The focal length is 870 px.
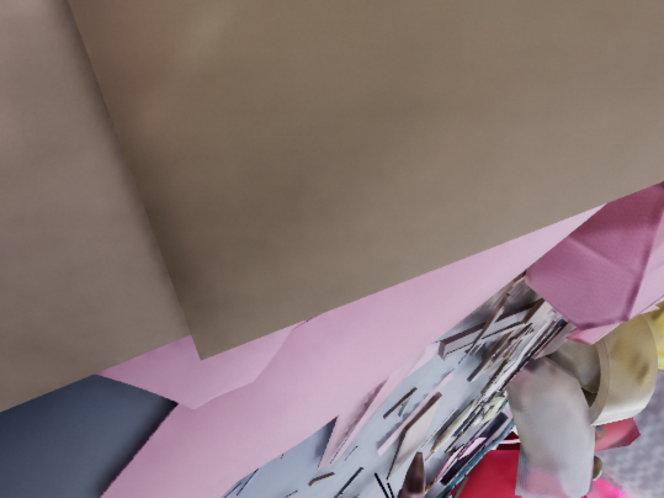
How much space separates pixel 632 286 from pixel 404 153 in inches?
9.32

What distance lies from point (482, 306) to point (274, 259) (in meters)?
0.252

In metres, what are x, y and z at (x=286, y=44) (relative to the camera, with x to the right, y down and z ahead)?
(-0.006, -0.027, 0.117)

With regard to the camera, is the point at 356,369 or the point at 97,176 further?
the point at 356,369

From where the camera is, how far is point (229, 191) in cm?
14.0

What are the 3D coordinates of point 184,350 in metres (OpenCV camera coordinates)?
(-0.035, 0.024, 0.205)

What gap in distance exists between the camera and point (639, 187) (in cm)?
20.1

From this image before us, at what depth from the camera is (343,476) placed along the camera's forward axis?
476 millimetres

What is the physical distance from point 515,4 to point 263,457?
225 mm

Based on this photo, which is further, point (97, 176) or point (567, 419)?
point (567, 419)

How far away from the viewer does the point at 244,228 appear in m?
0.151

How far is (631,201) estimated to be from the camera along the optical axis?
34.3 centimetres

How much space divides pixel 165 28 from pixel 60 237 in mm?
43

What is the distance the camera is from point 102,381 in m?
0.203

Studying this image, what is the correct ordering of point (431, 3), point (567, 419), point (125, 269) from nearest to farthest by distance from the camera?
1. point (431, 3)
2. point (125, 269)
3. point (567, 419)

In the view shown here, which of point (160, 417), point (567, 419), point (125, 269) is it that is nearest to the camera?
point (125, 269)

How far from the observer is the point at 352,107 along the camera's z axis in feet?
0.439

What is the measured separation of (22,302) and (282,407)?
146mm

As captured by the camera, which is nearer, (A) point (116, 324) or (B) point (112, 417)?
(A) point (116, 324)

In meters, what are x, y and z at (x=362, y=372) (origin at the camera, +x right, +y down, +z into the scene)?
(0.011, 0.042, 0.298)

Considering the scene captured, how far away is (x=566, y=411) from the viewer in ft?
2.058

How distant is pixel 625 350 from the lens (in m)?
0.625

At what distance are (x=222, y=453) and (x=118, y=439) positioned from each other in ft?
0.201
